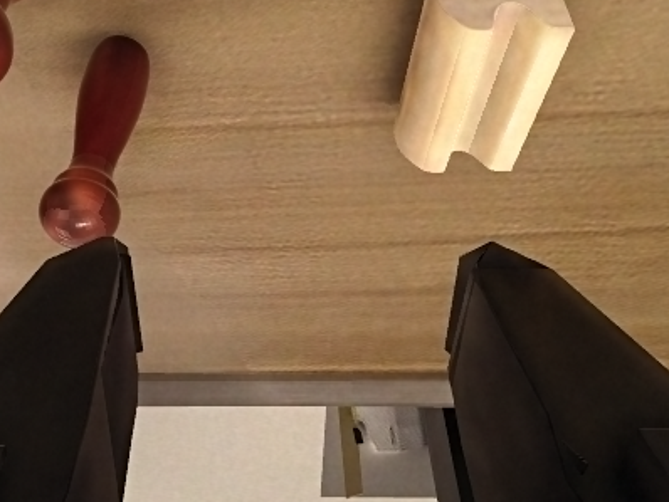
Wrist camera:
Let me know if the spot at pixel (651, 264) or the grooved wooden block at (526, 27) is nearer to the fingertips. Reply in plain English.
I'd say the grooved wooden block at (526, 27).
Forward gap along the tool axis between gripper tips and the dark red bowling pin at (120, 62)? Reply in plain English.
Approximately 9.7 cm.
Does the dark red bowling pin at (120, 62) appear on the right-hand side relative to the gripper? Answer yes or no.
No
